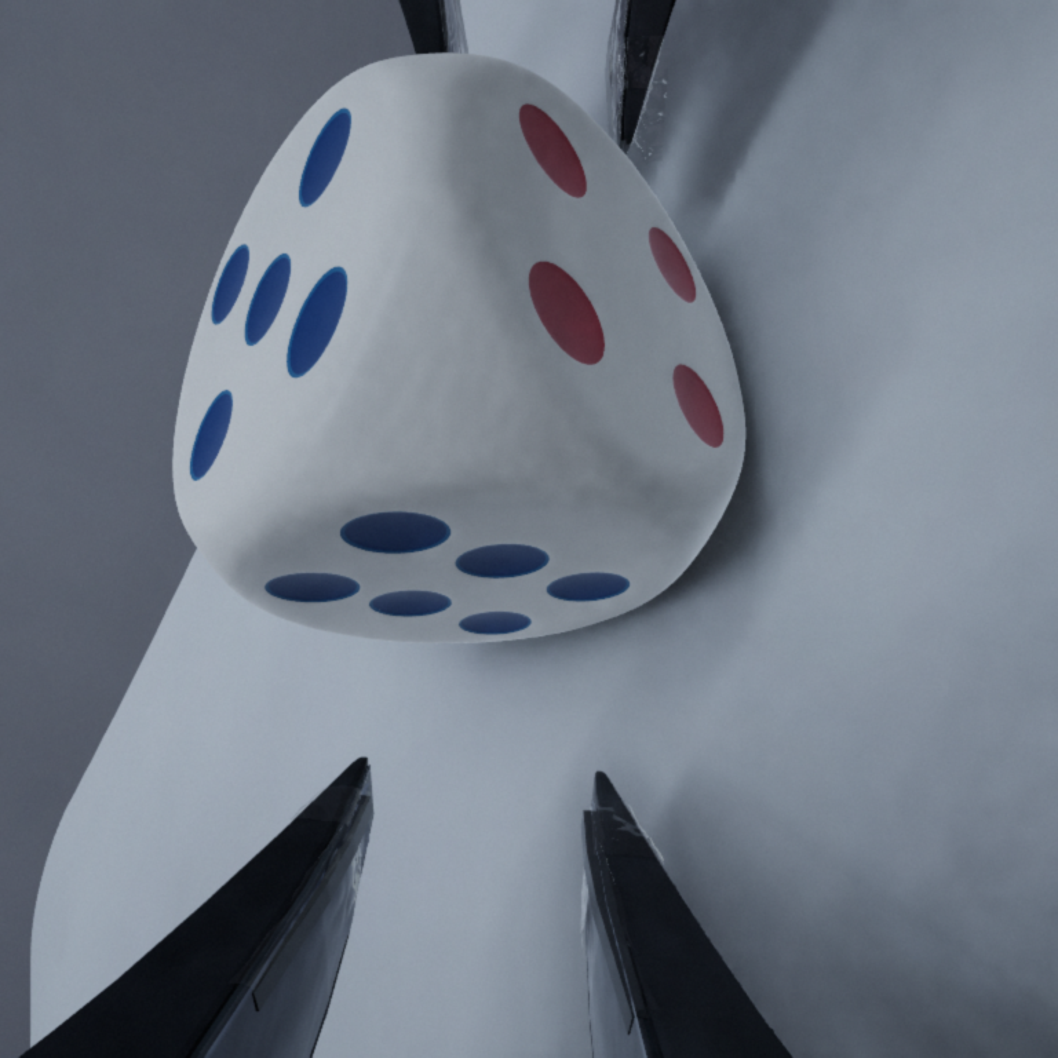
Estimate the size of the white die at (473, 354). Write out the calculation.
True span ≈ 10.1 cm
Opposite edges: (425, 643), (522, 66)
Apparent span = √((522 − 425)² + (643 − 66)²) = 585 px
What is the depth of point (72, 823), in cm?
36.3
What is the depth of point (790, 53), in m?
0.153
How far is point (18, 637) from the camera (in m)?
0.625
